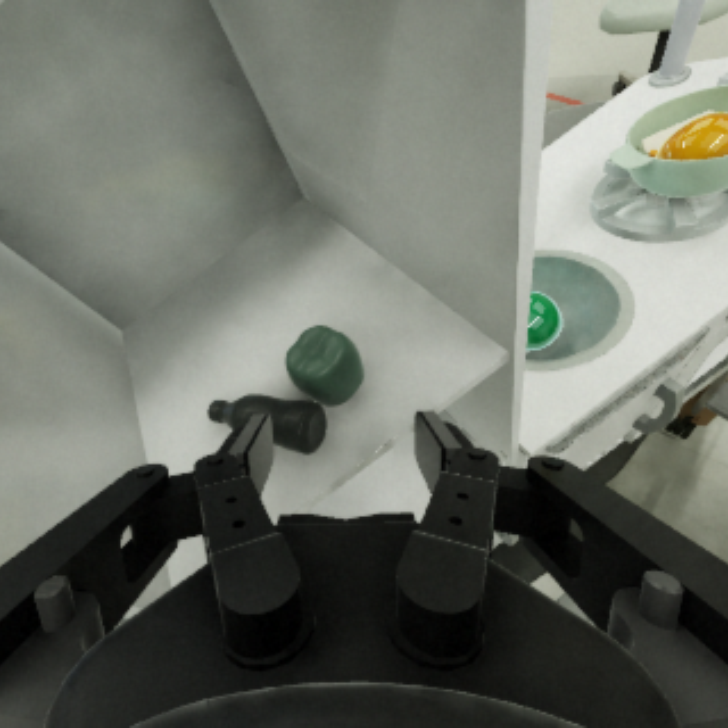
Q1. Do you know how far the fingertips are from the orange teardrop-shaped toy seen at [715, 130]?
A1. Around 43.1 centimetres.

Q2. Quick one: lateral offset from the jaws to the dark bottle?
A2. 2.1 centimetres to the left.

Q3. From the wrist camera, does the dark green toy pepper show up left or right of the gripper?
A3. Left.

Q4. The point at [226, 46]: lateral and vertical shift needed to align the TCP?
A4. 9.0 centimetres to the left and 23.8 centimetres up.

